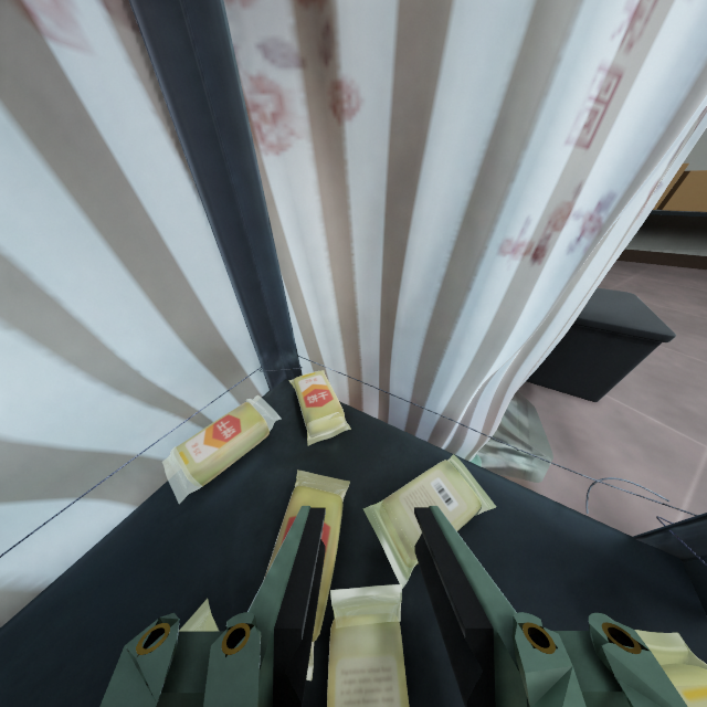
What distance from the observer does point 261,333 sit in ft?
0.725

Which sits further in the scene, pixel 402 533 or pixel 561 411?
pixel 561 411

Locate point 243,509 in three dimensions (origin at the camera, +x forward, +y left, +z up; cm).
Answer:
(16.7, 8.4, -12.0)

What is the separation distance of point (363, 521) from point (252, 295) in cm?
20.6

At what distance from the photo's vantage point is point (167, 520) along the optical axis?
16.2 centimetres

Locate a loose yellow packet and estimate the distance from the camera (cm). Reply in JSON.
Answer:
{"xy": [315, 417], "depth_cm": 20.2}

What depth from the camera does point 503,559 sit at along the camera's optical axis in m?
0.145

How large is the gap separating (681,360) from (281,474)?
167.2 cm

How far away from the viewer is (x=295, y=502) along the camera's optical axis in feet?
0.492

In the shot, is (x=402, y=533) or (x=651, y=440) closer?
(x=402, y=533)

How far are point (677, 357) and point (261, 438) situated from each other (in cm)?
170.4

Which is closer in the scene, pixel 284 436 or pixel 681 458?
pixel 284 436

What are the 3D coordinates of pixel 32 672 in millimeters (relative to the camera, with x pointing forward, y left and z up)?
(112, 165, -164)

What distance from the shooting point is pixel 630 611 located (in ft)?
0.417

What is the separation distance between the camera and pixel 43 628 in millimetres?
123

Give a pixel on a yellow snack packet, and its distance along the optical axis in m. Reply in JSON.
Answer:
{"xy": [373, 674], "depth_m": 0.098}

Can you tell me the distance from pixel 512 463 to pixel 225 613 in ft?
2.290

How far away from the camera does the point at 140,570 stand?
141 mm

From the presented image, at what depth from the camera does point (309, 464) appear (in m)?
0.193
